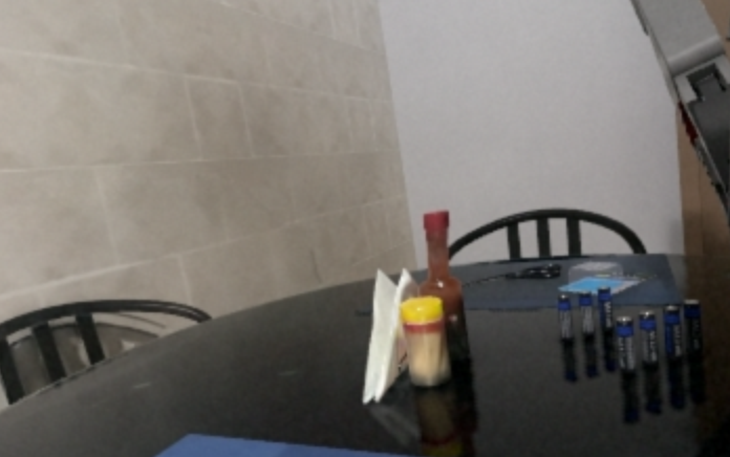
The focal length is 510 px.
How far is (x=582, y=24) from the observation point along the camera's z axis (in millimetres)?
1904

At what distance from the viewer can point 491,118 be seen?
211.6cm

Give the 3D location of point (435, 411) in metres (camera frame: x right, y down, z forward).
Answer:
(0.062, 0.159, 0.432)

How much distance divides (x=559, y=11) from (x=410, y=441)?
1959 mm

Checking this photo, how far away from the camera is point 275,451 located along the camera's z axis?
1.342 feet

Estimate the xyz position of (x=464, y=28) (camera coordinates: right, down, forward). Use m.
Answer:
(0.415, -0.810, 2.116)

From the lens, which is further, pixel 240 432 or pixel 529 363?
pixel 529 363

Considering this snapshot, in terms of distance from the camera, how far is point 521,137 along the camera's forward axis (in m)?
2.070

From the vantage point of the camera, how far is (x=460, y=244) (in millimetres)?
1220

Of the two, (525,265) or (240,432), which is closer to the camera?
(240,432)

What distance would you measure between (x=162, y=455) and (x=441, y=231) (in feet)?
1.076

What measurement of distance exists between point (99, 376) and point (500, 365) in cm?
53.5

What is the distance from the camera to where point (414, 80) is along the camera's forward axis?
2.254 meters

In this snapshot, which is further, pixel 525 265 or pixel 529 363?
pixel 525 265

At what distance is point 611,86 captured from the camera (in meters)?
1.886

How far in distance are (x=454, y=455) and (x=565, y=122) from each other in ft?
6.123

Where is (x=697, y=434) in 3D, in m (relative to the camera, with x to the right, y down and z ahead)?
(0.229, 0.142, 0.331)

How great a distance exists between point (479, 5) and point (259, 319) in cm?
171.4

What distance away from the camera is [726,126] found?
405 mm

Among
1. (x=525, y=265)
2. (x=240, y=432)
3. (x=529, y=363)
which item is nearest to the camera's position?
(x=240, y=432)

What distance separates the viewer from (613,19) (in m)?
1.852

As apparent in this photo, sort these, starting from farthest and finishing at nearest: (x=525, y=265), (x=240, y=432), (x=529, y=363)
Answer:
1. (x=525, y=265)
2. (x=529, y=363)
3. (x=240, y=432)

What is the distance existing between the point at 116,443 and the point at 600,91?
194.8 centimetres
